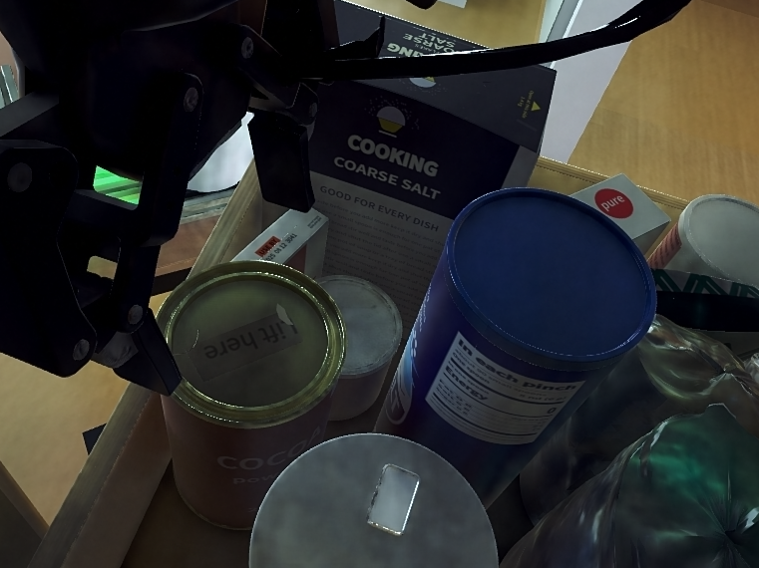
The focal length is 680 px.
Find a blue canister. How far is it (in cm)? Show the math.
Position in the image: (497, 398)
Opposite edges: (430, 284), (591, 393)
Apparent size = √((591 − 430)² + (393 − 284)²) = 194 px
True size ≈ 6.7 cm
Distance from the camera = focal length × true size ÷ apparent size = 680 × 6.7 ÷ 194 = 23.5 cm
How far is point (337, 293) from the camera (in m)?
0.38
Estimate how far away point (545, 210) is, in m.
0.25
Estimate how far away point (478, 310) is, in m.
0.21
